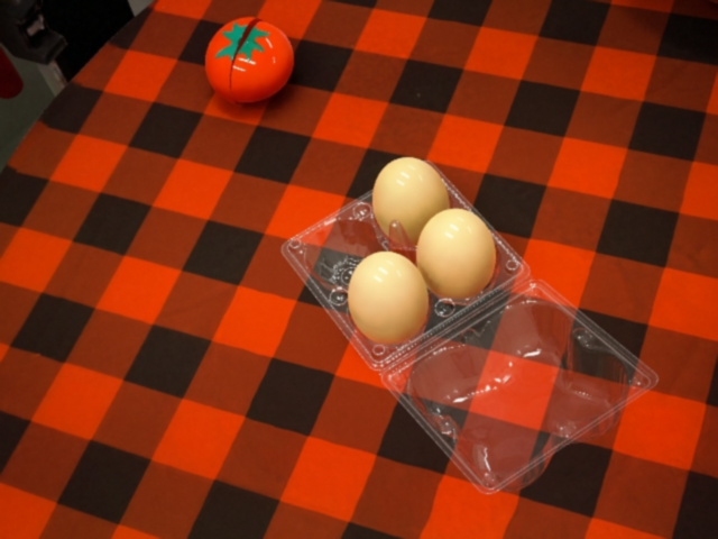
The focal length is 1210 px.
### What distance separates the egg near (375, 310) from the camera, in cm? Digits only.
64.9

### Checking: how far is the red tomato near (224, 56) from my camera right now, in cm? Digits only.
78.5

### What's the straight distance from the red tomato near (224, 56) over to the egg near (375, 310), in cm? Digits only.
23.1

